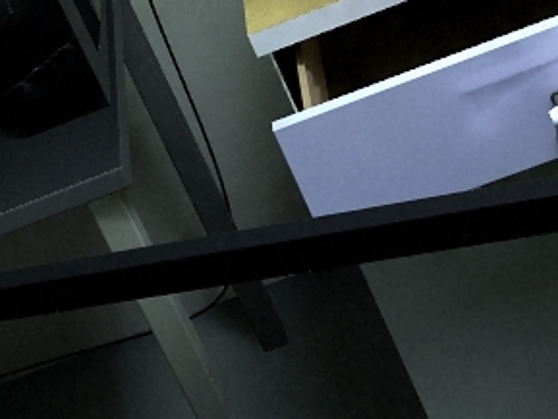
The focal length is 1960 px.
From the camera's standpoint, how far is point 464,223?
1.116 m

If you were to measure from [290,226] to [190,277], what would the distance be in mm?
73

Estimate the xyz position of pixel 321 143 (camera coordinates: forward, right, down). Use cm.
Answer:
(176.7, 3.8, -5.9)

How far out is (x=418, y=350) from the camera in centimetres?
209.2

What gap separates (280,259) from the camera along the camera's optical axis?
3.821ft

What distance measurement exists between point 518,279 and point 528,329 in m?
0.065

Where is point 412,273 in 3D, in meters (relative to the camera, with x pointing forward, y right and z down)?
(2.041, 0.138, 0.066)

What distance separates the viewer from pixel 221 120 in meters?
3.025

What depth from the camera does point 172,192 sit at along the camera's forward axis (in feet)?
10.114

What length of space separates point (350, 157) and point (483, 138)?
0.396 ft

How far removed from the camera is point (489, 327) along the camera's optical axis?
6.832 feet

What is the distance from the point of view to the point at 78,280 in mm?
1214

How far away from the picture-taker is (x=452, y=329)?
2.081 meters

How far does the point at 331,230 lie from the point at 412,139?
637 millimetres

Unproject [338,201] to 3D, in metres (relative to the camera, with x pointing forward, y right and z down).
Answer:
(1.800, 0.055, -0.007)

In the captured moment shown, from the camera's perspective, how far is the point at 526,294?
206.3 cm
